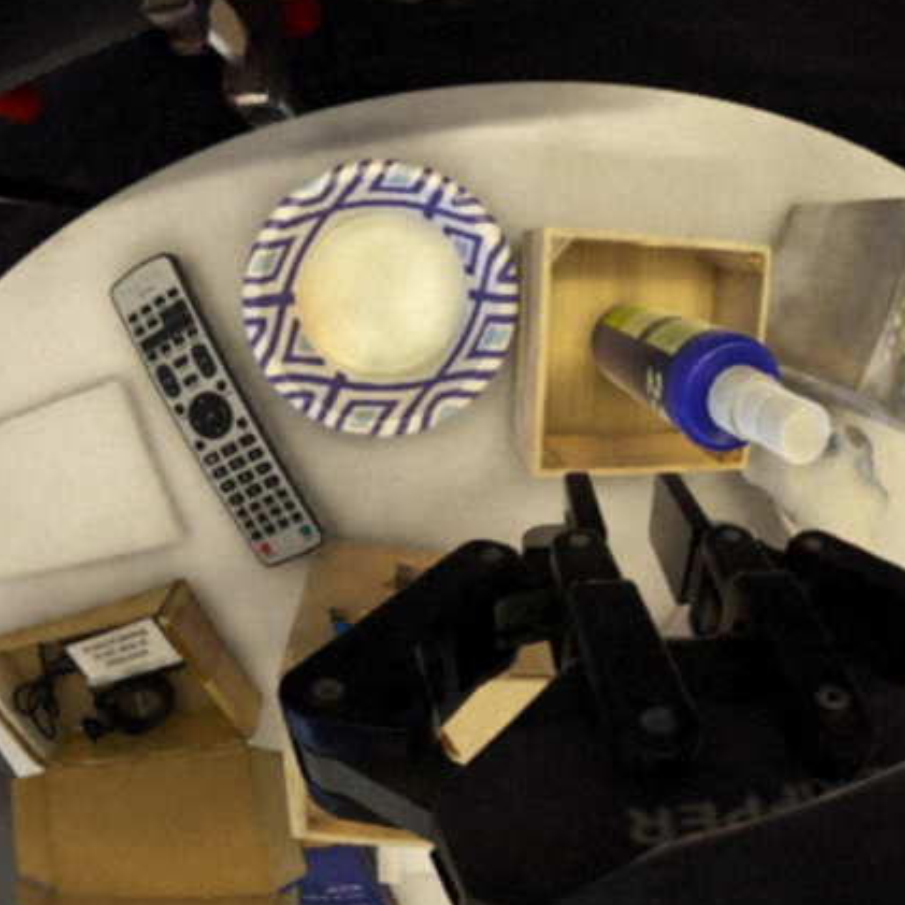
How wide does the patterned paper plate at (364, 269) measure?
approximately 14.9 cm

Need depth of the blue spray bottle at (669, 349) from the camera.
approximately 25.3 cm

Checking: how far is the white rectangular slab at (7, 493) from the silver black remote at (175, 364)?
approximately 19.5 cm

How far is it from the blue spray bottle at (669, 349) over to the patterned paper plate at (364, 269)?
approximately 18.2 cm

